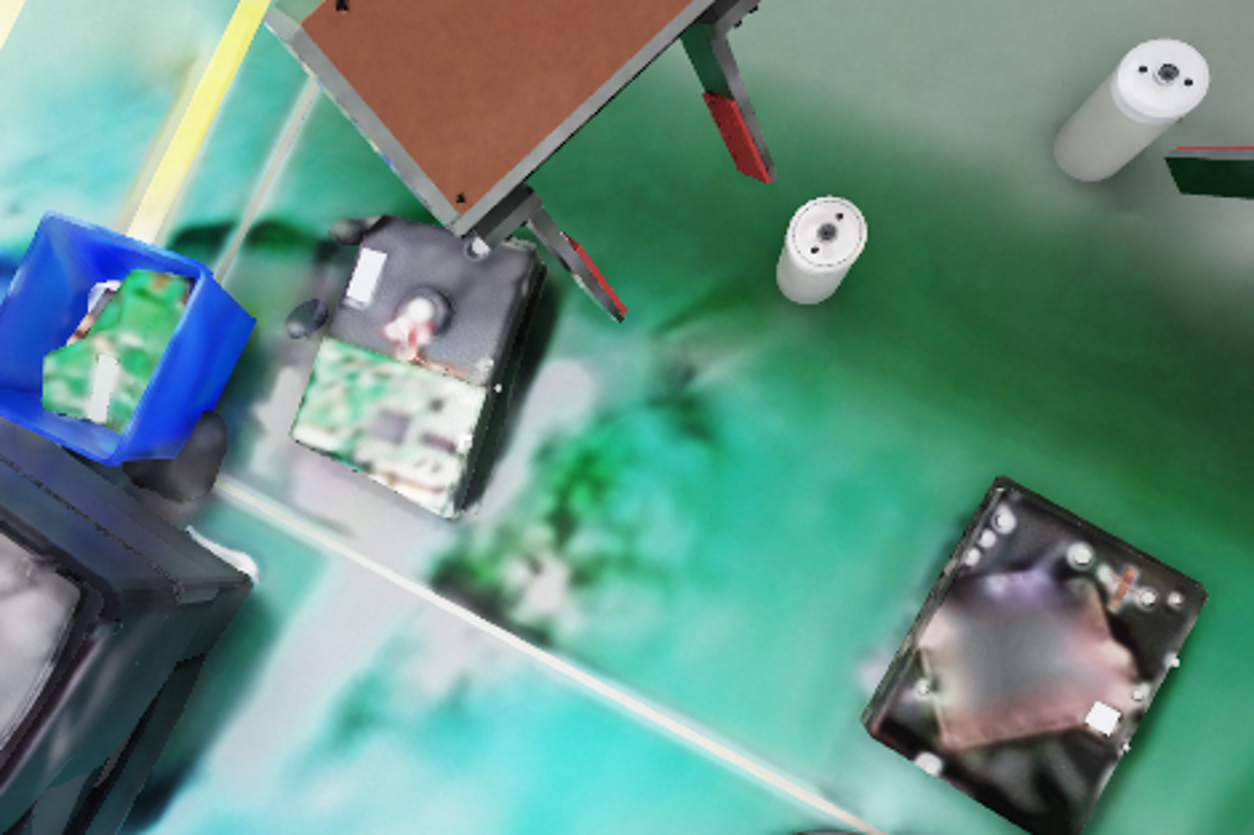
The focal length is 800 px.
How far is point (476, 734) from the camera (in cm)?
42.2
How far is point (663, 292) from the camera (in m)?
0.434
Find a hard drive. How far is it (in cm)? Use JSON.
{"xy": [1044, 596], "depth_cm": 37.3}
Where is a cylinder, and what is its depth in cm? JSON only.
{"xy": [807, 265], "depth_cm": 36.4}
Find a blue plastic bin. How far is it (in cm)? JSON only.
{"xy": [62, 273], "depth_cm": 45.0}
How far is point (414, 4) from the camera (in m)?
0.238
